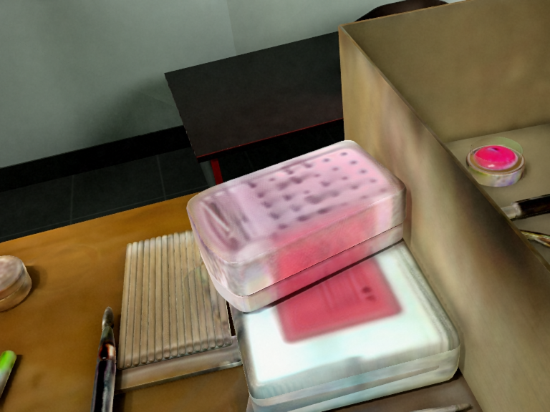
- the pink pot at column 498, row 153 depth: 39.5 cm.
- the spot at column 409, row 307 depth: 27.7 cm.
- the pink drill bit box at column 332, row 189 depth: 29.9 cm.
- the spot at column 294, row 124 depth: 146.2 cm.
